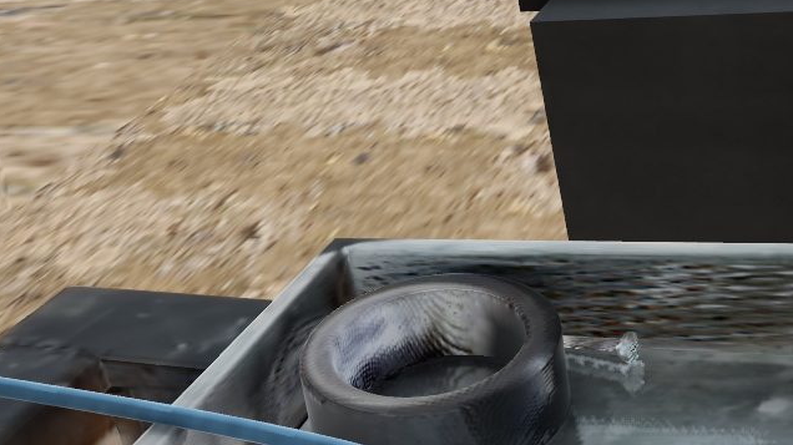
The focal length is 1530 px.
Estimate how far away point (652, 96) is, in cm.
57.2
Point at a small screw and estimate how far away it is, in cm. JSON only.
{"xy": [592, 344], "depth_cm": 35.1}
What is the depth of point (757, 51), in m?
0.549
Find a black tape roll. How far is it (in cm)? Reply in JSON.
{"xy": [418, 320], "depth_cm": 35.9}
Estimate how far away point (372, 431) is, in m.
0.315
